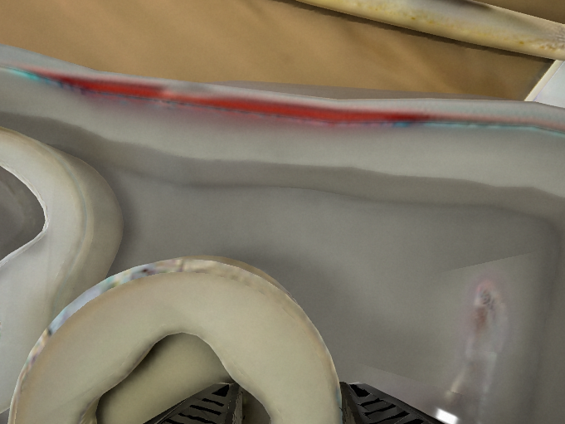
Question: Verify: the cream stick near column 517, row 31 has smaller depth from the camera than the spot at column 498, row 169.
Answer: no

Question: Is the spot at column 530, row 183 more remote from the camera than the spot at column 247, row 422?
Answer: yes

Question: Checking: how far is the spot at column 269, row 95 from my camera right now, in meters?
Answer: 0.128 m

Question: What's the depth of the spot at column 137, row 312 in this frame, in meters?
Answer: 0.098 m

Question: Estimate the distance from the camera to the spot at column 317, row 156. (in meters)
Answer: 0.150 m

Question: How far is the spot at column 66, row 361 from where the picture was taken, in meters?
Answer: 0.097 m

